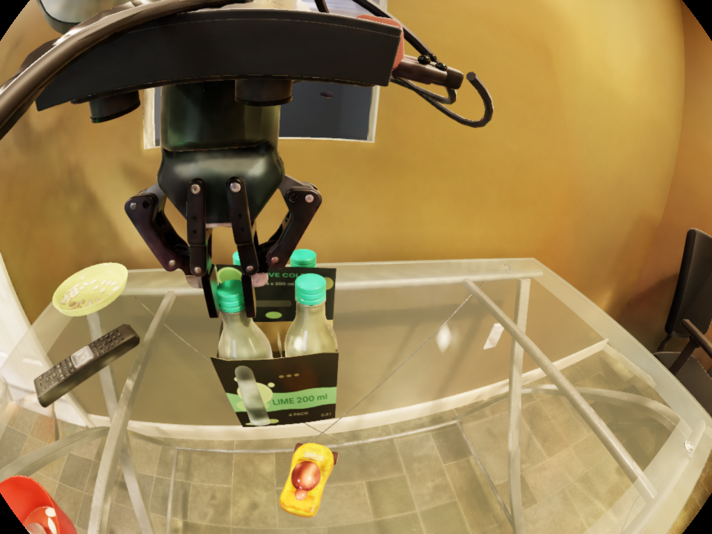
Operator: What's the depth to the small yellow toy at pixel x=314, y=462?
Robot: 224mm
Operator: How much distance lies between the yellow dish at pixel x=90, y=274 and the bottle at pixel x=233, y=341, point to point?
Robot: 556mm
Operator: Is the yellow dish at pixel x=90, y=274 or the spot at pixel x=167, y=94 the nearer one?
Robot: the spot at pixel x=167, y=94
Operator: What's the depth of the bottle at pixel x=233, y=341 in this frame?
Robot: 217mm
